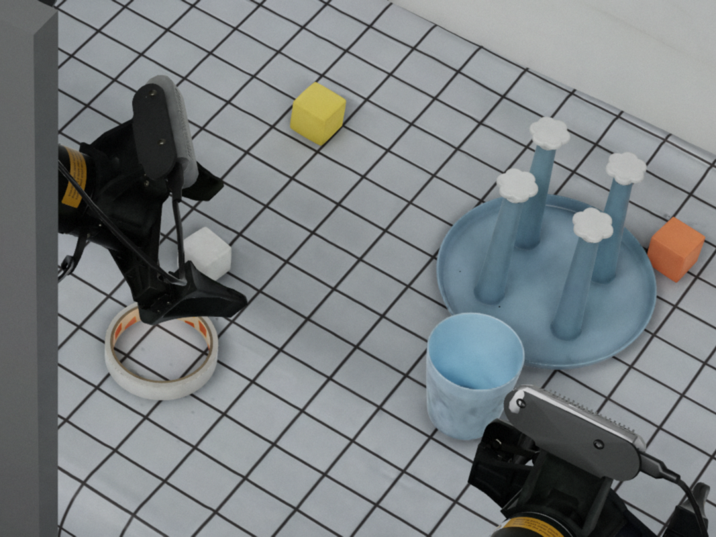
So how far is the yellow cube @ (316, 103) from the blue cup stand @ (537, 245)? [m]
I get 0.23 m.

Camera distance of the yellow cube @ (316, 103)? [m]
About 1.93 m from the camera.

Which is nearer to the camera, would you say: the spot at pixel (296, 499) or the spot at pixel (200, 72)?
The spot at pixel (296, 499) sits closer.

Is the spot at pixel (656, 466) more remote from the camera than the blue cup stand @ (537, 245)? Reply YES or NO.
NO.

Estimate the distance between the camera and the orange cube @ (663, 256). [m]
1.88 m, roughly.

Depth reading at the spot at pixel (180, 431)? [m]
Approximately 1.75 m.

